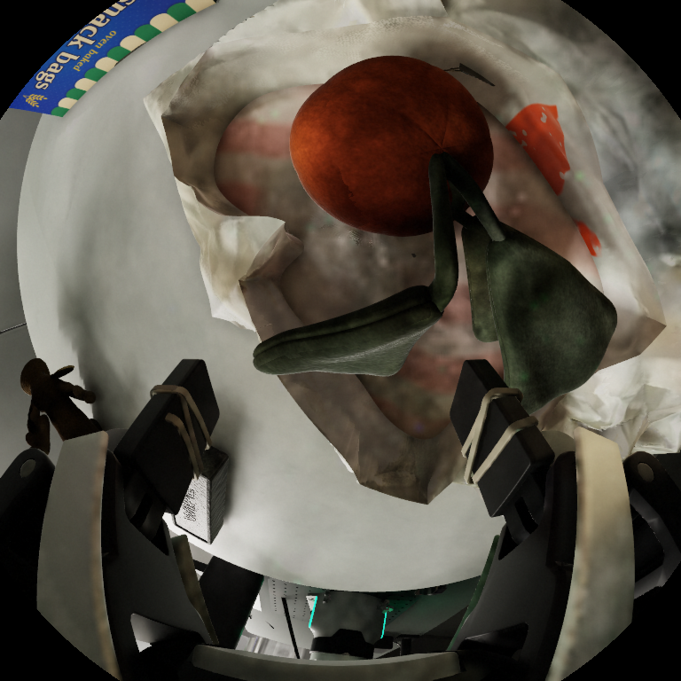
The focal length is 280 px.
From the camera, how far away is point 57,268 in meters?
0.19

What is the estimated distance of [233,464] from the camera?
0.676 ft

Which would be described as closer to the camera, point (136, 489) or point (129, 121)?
point (136, 489)

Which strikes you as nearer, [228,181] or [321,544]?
[228,181]

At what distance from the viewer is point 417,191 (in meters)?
0.07

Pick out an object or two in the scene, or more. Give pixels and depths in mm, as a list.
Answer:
- brown toy (49, 395): 172 mm
- round orange-red produce (422, 121): 60 mm

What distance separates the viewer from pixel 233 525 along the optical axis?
0.24m

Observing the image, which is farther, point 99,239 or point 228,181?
point 99,239

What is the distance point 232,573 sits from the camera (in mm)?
392

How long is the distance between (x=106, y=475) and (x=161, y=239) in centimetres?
18.1

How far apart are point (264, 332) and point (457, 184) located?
106mm

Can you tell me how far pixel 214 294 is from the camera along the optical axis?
0.14 m

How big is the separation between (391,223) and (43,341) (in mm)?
453

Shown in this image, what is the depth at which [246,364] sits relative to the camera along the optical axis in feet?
0.57

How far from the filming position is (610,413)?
0.10m

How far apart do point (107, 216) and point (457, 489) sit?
0.36 metres

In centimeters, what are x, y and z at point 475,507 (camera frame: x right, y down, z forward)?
(11.2, 13.8, 18.4)

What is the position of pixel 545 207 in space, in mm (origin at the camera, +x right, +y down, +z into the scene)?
(116, -75, 116)
